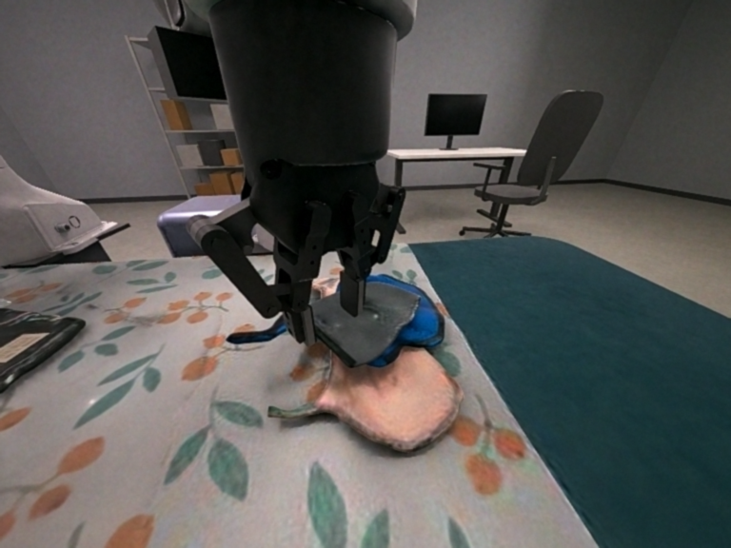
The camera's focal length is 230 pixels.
Input: i need the depth for the pink cloth at (x=382, y=399)
A rough figure will do.
Output: The estimated depth of the pink cloth at (x=382, y=399) from the camera is 7 in.
Input: Quick one: depth of point (x=343, y=512)? A rough figure will do.
Output: From where the picture was taken, point (x=343, y=512) is about 5 in away.
Input: the depth at point (x=350, y=230)? A rough figure will do.
Output: Seen from the camera, point (x=350, y=230) lies at a depth of 6 in.
Input: How far is point (x=251, y=52) from me, looking through this camera? A rough figure will do.
Output: Seen from the camera, point (x=251, y=52) lies at a depth of 3 in.
Input: Which sits closer to the camera, point (x=295, y=110) or point (x=286, y=228), in this frame?
Output: Comparing point (x=295, y=110) and point (x=286, y=228), the smaller distance from the camera belongs to point (x=295, y=110).
Input: Point (x=436, y=505) — depth? A rough figure will do.
Output: Point (x=436, y=505) sits 5 in from the camera.
Input: What's the distance between point (x=286, y=228) and the pink cloth at (x=382, y=399)? A rough figure will do.
Output: A straight line from point (x=286, y=228) to the pink cloth at (x=382, y=399) would be 6 in long.
Input: Give me the direct distance from point (x=251, y=52) to point (x=436, y=505). A rough figure will do.
Output: The Euclidean distance from point (x=251, y=52) to point (x=436, y=505) measures 9 in.
